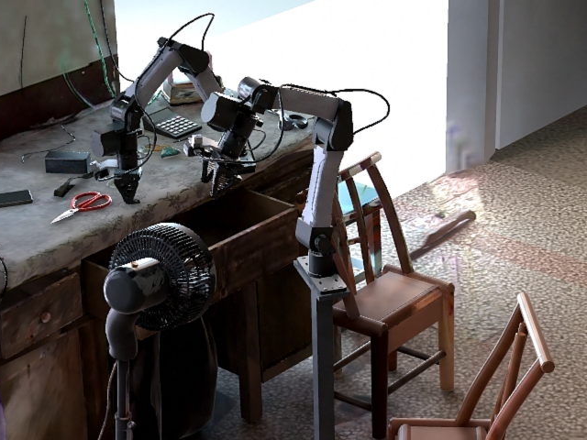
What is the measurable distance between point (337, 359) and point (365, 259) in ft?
1.366

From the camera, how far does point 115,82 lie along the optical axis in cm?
525.7

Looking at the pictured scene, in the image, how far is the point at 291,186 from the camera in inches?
193.21

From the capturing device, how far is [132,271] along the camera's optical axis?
3.948 metres

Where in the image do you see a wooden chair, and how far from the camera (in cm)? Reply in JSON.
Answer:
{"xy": [506, 413], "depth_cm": 403.6}

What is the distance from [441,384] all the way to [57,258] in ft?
4.980

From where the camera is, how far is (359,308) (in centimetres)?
498.8

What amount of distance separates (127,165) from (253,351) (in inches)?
34.02

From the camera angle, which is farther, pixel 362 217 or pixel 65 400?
pixel 362 217

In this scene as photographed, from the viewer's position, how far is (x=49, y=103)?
5070 mm

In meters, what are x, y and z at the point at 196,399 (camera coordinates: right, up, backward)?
(-0.290, -0.537, -4.941)

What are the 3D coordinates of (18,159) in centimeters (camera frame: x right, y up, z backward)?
(-80.5, 17.9, -483.4)

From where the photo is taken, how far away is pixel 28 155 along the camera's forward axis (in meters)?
4.858

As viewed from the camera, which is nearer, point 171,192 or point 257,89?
point 257,89

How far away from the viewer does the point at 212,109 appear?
3.723m

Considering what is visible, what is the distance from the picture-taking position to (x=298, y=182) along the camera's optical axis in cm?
492.9

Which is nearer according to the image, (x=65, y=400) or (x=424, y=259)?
(x=65, y=400)

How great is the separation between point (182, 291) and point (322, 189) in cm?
42.7
